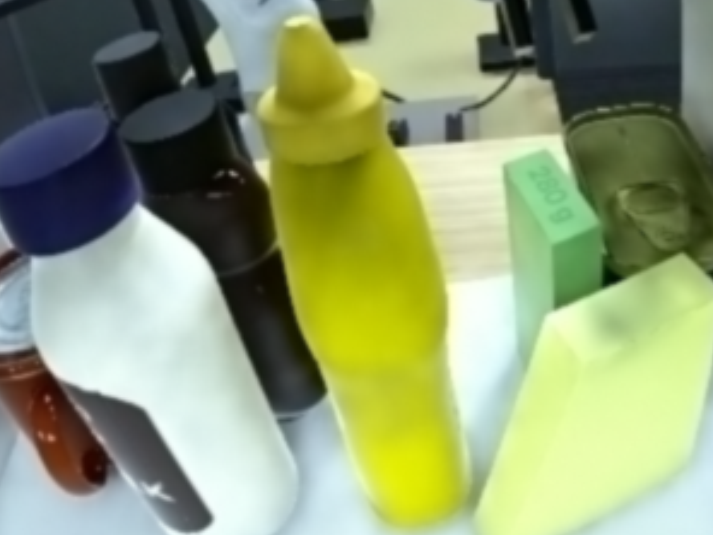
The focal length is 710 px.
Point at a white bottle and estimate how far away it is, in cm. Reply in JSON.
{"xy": [181, 379], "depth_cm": 19.8}
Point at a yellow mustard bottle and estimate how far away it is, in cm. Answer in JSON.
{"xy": [410, 473], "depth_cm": 22.2}
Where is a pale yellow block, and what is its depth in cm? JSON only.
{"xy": [644, 377], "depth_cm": 18.2}
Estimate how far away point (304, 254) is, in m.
0.184
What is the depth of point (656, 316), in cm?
17.6
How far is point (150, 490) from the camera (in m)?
0.225
